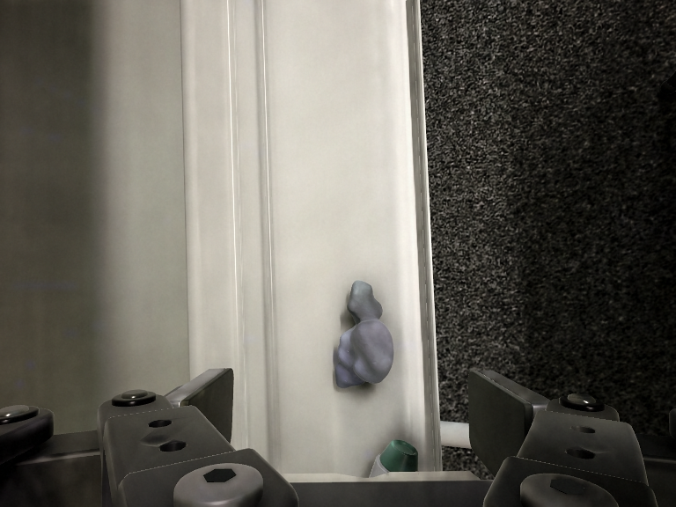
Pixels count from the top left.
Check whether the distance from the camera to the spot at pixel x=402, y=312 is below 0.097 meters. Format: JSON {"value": false}
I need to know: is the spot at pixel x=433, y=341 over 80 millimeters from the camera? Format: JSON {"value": true}
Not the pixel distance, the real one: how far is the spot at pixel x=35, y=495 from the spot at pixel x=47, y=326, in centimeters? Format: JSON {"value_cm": 41.3}
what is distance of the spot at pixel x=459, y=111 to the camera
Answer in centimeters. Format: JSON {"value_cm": 81.6}
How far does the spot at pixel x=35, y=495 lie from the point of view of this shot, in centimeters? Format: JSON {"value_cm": 6.9}
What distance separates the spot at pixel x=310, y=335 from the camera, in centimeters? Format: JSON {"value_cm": 19.0}
